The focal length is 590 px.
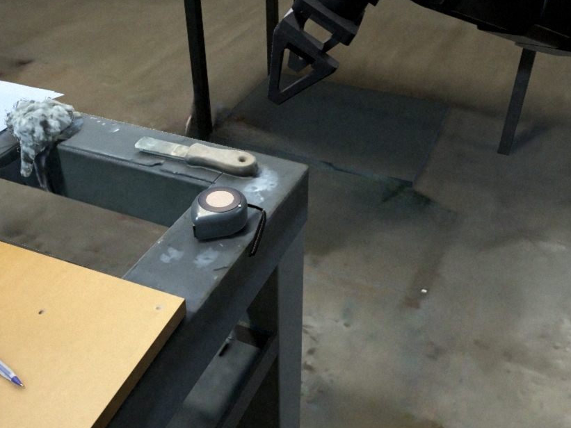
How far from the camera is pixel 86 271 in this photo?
62.0 cm

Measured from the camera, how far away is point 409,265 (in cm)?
201.6

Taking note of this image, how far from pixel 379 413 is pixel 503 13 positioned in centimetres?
120.8

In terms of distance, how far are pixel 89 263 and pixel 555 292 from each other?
60.88 inches

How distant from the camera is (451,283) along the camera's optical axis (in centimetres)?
194.7

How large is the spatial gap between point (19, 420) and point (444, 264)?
1.715 meters

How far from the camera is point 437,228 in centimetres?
217.5

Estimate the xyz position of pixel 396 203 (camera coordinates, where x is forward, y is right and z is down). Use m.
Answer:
(2.294, 0.428, -0.039)

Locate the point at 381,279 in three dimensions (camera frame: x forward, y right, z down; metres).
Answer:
(1.964, 0.317, 0.217)

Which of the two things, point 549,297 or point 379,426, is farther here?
point 549,297

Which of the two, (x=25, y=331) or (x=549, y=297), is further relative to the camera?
(x=549, y=297)

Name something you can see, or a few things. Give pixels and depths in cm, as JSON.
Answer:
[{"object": "putty knife", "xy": [194, 158], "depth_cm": 80.5}, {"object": "grey tape measure", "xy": [218, 209], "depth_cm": 68.0}]

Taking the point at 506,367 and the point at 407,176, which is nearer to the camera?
the point at 506,367

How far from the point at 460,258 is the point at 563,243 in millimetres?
392

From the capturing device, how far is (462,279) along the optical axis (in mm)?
1962

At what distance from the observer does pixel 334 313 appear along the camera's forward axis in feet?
6.054

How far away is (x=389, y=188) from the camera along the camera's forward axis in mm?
2376

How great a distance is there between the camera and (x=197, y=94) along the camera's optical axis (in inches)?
99.94
